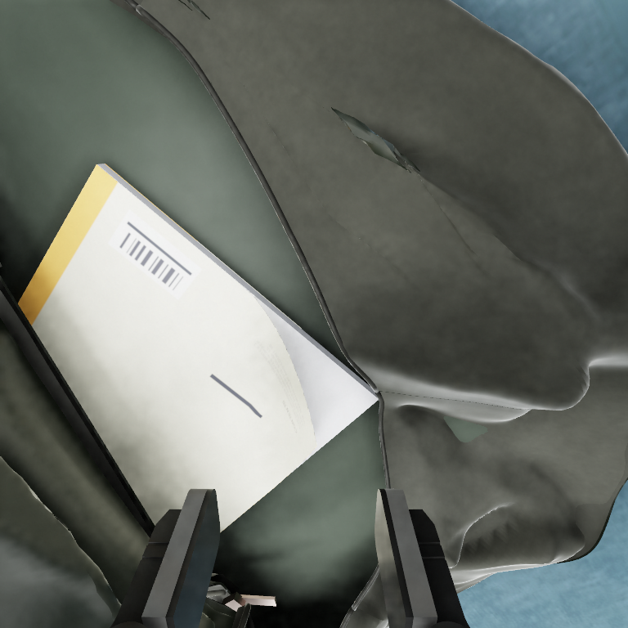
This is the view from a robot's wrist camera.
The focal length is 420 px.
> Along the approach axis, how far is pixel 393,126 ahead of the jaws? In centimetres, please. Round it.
Estimated 3 cm.
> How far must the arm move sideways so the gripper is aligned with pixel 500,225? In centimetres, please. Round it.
Maybe 5 cm right.
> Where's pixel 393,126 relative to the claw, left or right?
It's right for pixel 393,126.
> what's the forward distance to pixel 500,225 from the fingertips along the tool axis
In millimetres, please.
7 mm along the approach axis.
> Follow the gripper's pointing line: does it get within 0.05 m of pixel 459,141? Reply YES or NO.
NO
